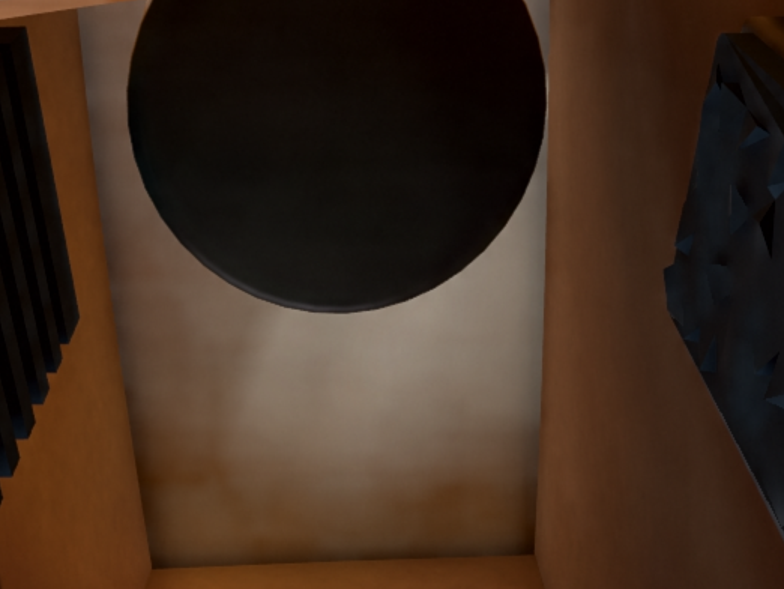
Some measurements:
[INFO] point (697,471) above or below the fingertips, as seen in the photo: below
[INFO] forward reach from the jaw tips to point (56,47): 0.164 m
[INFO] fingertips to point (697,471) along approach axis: 0.045 m
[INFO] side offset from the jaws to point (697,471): right: 0.052 m
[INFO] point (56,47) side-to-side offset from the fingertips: left: 0.070 m
